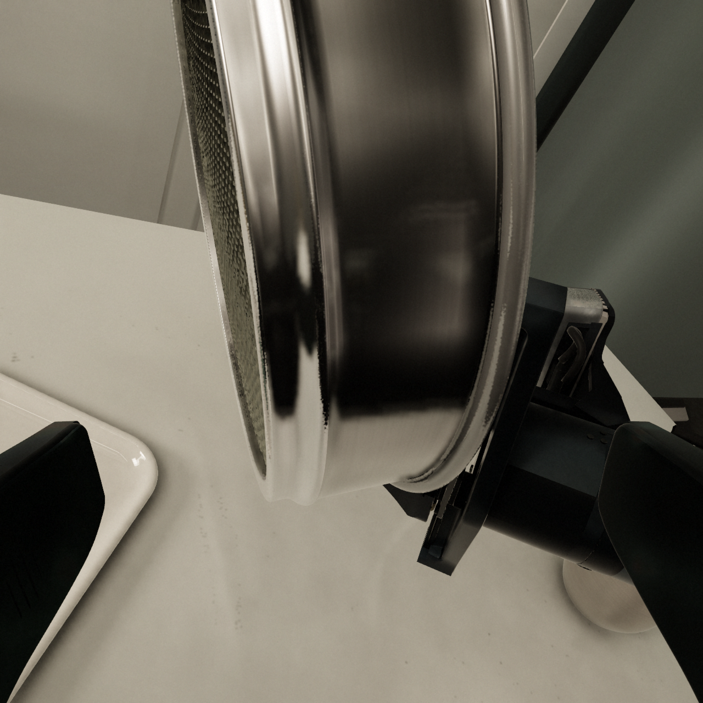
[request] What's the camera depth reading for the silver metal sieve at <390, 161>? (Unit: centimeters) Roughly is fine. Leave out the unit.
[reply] 8
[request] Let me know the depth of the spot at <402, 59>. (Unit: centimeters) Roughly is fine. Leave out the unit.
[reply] 8
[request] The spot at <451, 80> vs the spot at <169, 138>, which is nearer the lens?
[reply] spot at <451, 80>
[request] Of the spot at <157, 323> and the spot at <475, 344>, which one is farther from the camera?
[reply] spot at <157, 323>
